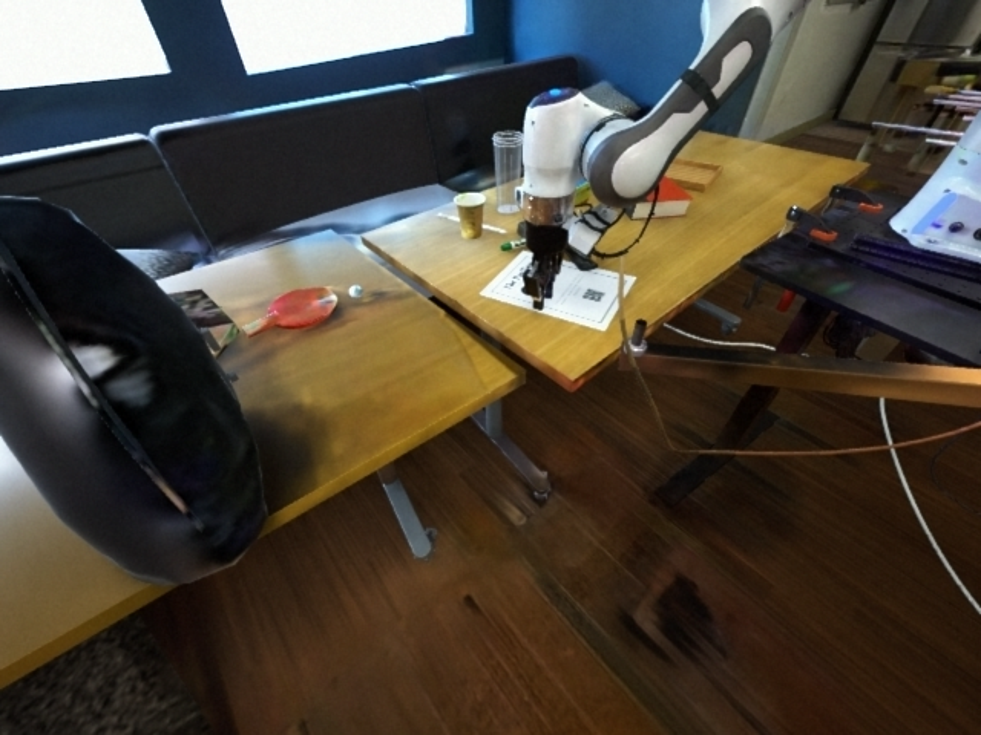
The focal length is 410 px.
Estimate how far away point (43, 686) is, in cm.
100.6
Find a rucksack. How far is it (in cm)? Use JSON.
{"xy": [115, 429], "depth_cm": 37.2}
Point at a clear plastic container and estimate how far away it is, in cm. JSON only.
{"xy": [506, 160], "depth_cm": 108.0}
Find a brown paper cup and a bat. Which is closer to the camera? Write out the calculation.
Brown paper cup: at (474, 228), depth: about 105.6 cm
Bat: at (310, 303), depth: about 84.5 cm
Compare the depths: 84.5 < 105.6
Answer: bat
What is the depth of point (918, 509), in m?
1.290
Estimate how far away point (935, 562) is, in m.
1.173
